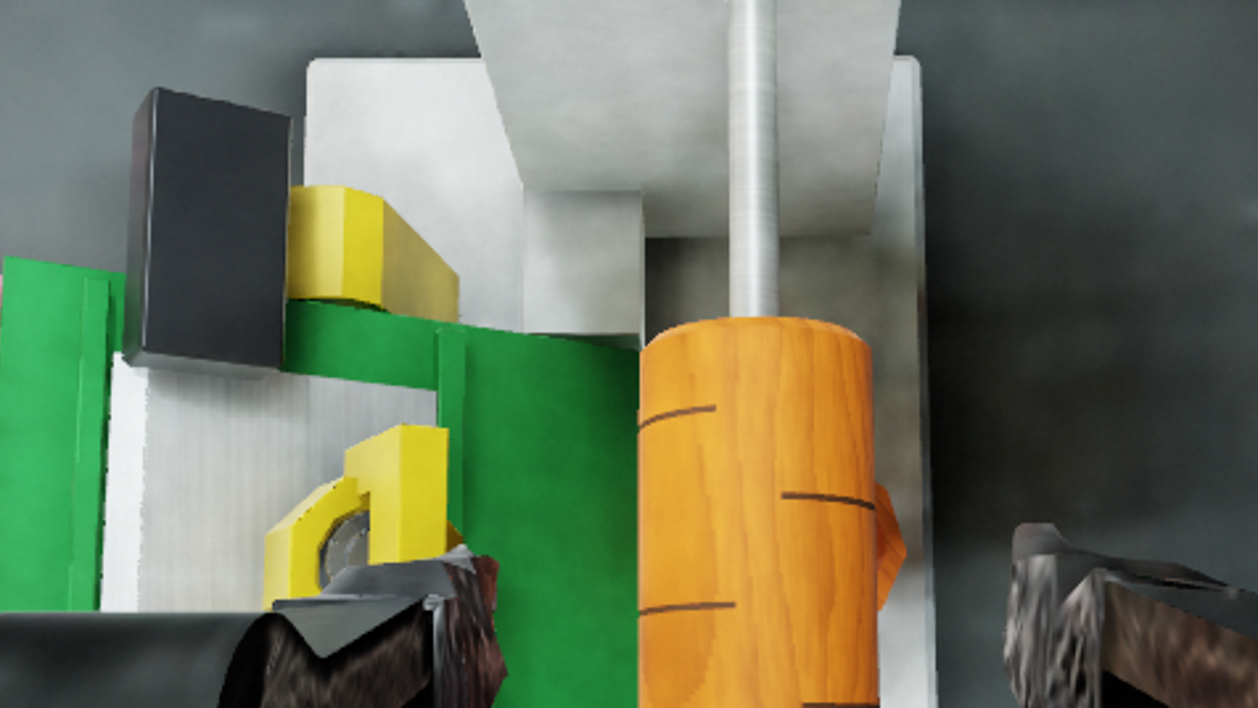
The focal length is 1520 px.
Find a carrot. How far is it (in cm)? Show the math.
Location: (733, 418)
Opposite edges: (640, 578), (877, 578)
Apparent size = 877 − 640 = 237 px
Physical size ≈ 2.7 cm
Distance from the camera = focal length × physical size ÷ apparent size = 1520 × 2.7 ÷ 237 = 17.3 cm
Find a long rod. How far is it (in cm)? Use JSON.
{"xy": [746, 54], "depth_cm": 18.5}
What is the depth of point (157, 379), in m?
0.215
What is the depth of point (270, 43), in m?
0.304
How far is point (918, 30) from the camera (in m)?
0.304
